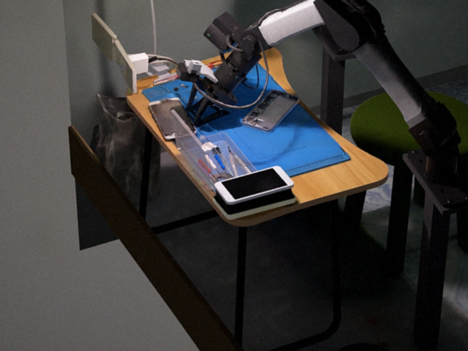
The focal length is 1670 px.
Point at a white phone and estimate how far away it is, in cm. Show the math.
Position in the image: (273, 175)
Edges: (219, 194), (288, 175)
Size in pixels = sqrt((288 - 219)^2 + (194 - 175)^2) = 72 px
Actual size: about 15.2 cm
Distance from the camera = focal length * actual size / size in pixels = 1670 * 15.2 / 72 = 352.6 cm
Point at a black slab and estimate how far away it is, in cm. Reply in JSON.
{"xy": [273, 199], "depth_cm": 338.3}
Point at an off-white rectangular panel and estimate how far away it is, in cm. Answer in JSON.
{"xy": [108, 41], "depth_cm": 371.9}
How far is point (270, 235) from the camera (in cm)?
403.4
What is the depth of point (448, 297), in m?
3.857
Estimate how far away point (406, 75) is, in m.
3.365
